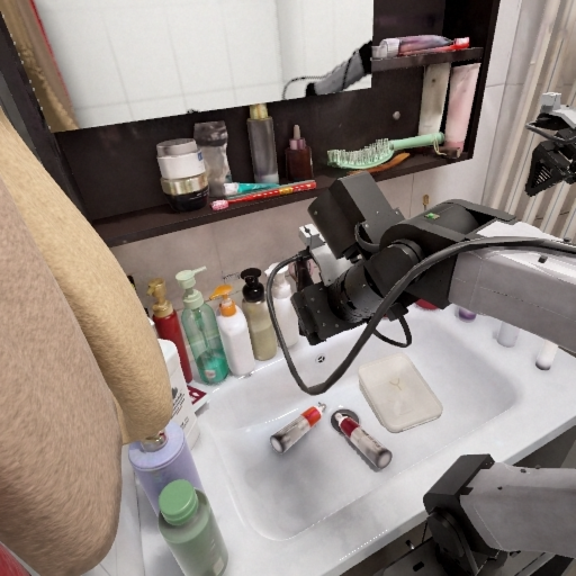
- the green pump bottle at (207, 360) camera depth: 0.70 m
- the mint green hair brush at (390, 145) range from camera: 0.71 m
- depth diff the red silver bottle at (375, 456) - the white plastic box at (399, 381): -0.12 m
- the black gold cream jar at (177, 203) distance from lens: 0.58 m
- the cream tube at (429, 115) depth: 0.74 m
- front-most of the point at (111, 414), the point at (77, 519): The point at (77, 519)
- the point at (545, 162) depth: 0.56 m
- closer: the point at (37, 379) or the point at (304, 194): The point at (37, 379)
